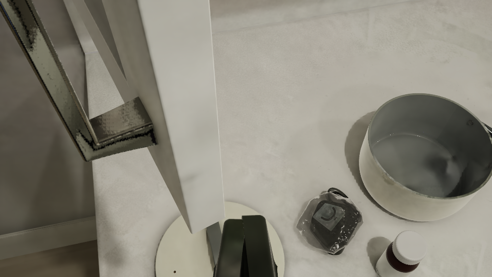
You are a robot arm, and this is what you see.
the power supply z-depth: 0.742 meters.
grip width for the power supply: 0.091 meters.
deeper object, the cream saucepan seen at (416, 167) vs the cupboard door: The cream saucepan.
